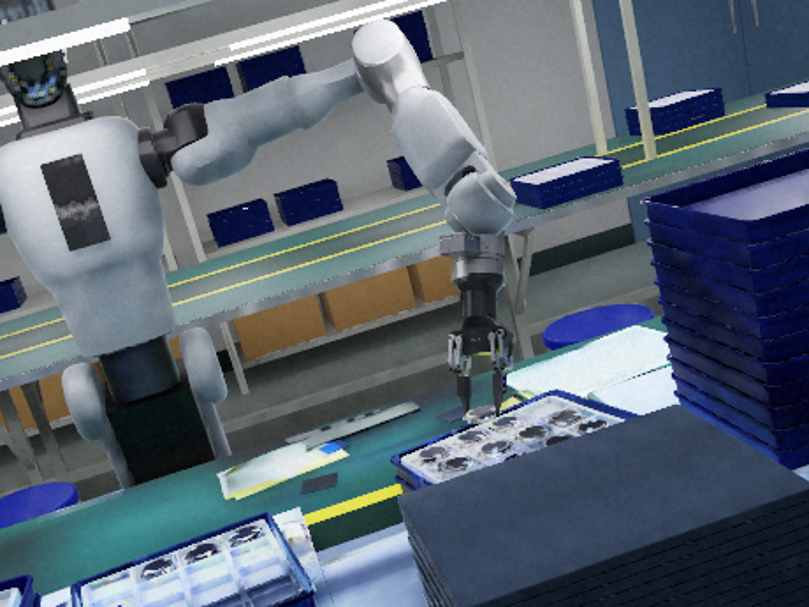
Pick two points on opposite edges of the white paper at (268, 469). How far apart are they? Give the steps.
Physical size ≈ 17.5 cm
Edges: (221, 488), (318, 450)
Size in the image = √((318 - 221)² + (488 - 450)²) = 104 px
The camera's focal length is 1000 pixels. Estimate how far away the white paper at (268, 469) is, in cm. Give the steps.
Distance = focal length × physical size / size in the image = 1000 × 17.5 / 104 = 168.3 cm
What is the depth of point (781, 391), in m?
1.159
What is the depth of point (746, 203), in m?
1.283
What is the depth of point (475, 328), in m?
1.430
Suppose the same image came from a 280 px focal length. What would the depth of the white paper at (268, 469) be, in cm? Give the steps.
Distance = focal length × physical size / size in the image = 280 × 17.5 / 104 = 47.1 cm
